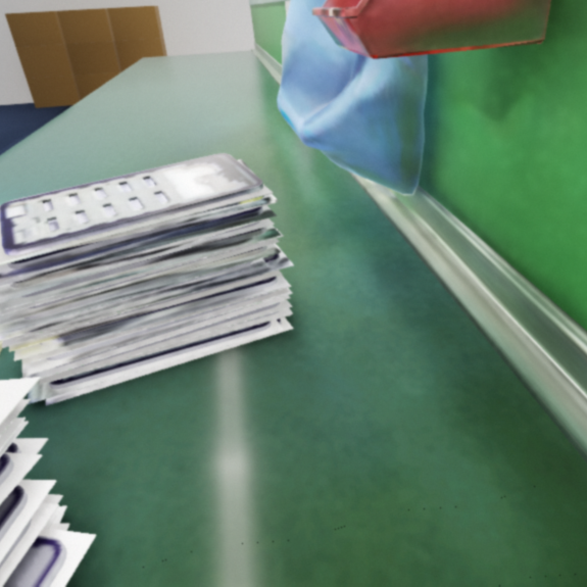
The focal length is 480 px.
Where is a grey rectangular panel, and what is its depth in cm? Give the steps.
Pixel: (75, 214)
Edge pixels: (1, 231), (248, 169)
Size in the image = sqrt((248 - 1)^2 + (231 - 169)^2) = 255 px
Real size ≈ 16.3 cm
Distance = focal length * real size / size in the image = 480 * 16.3 / 255 = 30.7 cm
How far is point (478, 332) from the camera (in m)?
0.373
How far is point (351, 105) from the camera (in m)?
0.431
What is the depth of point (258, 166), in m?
0.784
